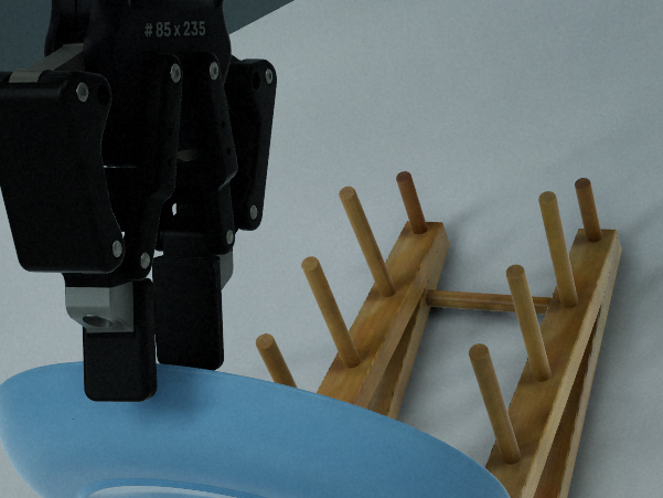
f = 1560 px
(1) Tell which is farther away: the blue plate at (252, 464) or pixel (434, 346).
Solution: Pixel (434, 346).
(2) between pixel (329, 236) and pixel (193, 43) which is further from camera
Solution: Pixel (329, 236).
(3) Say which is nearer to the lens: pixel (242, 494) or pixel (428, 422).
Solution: Pixel (242, 494).
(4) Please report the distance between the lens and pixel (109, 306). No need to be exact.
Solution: Approximately 46 centimetres.
